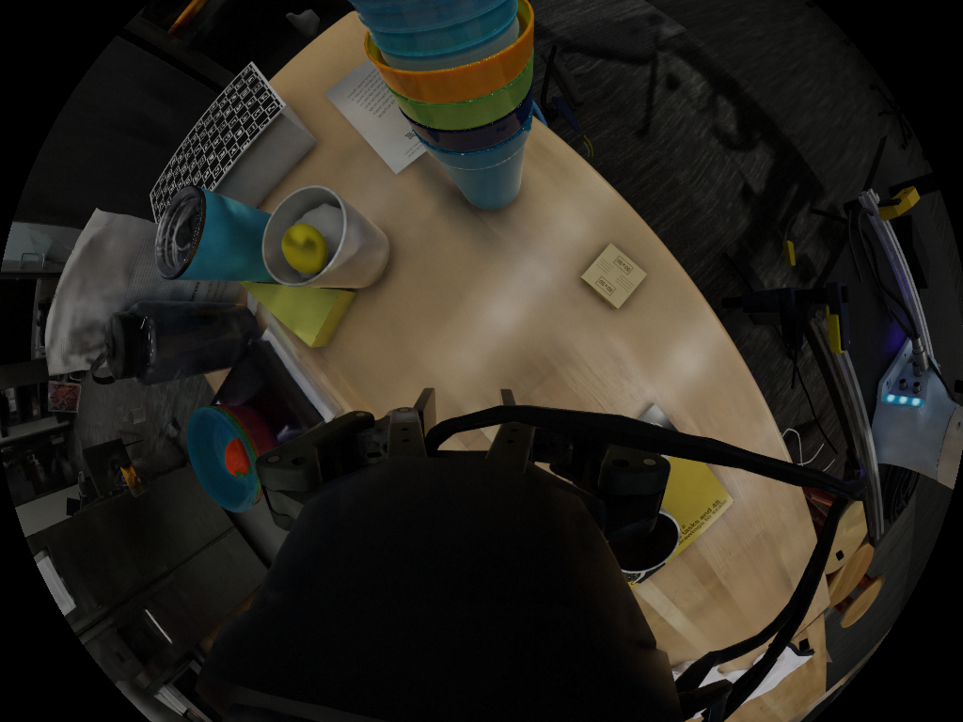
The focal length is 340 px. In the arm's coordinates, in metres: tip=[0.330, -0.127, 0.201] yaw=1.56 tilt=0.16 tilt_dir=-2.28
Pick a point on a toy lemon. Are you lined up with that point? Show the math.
Toy lemon: pixel (302, 246)
Spot straight below the gripper: (494, 369)
Gap right in the picture ≈ -0.142 m
Gap up in the picture ≈ 0.111 m
Picture right, in the arm's axes = (cos(yaw), sin(yaw)) = (cos(1.56), sin(1.56)) = (0.011, 1.000)
Picture up, in the arm's axes = (-sin(yaw), cos(yaw)) = (-1.000, 0.011)
Move = gap right × picture right + gap up × picture up = -0.142 × (0.011, 1.000) + 0.111 × (-1.000, 0.011) = (-0.113, -0.141) m
Goal = tip + move = (0.330, -0.127) + (-0.113, -0.141) = (0.217, -0.268) m
Distance to move = √((-0.113)² + (-0.141)²) = 0.181 m
Lined up (within 0.02 m)? 0.181 ≥ 0.02, so no
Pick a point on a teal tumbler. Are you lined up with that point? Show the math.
Teal tumbler: pixel (225, 232)
Spot straight below the gripper: (494, 369)
Gap right in the picture ≈ -0.225 m
Gap up in the picture ≈ 0.136 m
Picture right, in the arm's axes = (cos(yaw), sin(yaw)) = (cos(1.56), sin(1.56)) = (0.011, 1.000)
Picture up, in the arm's axes = (-sin(yaw), cos(yaw)) = (-1.000, 0.011)
Move = gap right × picture right + gap up × picture up = -0.225 × (0.011, 1.000) + 0.136 × (-1.000, 0.011) = (-0.138, -0.224) m
Goal = tip + move = (0.330, -0.127) + (-0.138, -0.224) = (0.192, -0.351) m
Distance to move = √((-0.138)² + (-0.224)²) = 0.263 m
Lined up (within 0.02 m)? 0.263 ≥ 0.02, so no
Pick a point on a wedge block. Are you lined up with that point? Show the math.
Wedge block: pixel (314, 306)
Spot straight below the gripper: (494, 369)
Gap right in the picture ≈ -0.195 m
Gap up in the picture ≈ 0.071 m
Picture right, in the arm's axes = (cos(yaw), sin(yaw)) = (cos(1.56), sin(1.56)) = (0.011, 1.000)
Picture up, in the arm's axes = (-sin(yaw), cos(yaw)) = (-1.000, 0.011)
Move = gap right × picture right + gap up × picture up = -0.195 × (0.011, 1.000) + 0.071 × (-1.000, 0.011) = (-0.073, -0.194) m
Goal = tip + move = (0.330, -0.127) + (-0.073, -0.194) = (0.257, -0.321) m
Distance to move = √((-0.073)² + (-0.194)²) = 0.207 m
Lined up (within 0.02 m)? 0.207 ≥ 0.02, so no
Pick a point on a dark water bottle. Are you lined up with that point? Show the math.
Dark water bottle: pixel (217, 340)
Spot straight below the gripper: (494, 369)
Gap right in the picture ≈ -0.316 m
Gap up in the picture ≈ 0.037 m
Picture right, in the arm's axes = (cos(yaw), sin(yaw)) = (cos(1.56), sin(1.56)) = (0.011, 1.000)
Picture up, in the arm's axes = (-sin(yaw), cos(yaw)) = (-1.000, 0.011)
Move = gap right × picture right + gap up × picture up = -0.316 × (0.011, 1.000) + 0.037 × (-1.000, 0.011) = (-0.040, -0.316) m
Goal = tip + move = (0.330, -0.127) + (-0.040, -0.316) = (0.290, -0.443) m
Distance to move = √((-0.040)² + (-0.316)²) = 0.319 m
Lined up (within 0.02 m)? 0.319 ≥ 0.02, so no
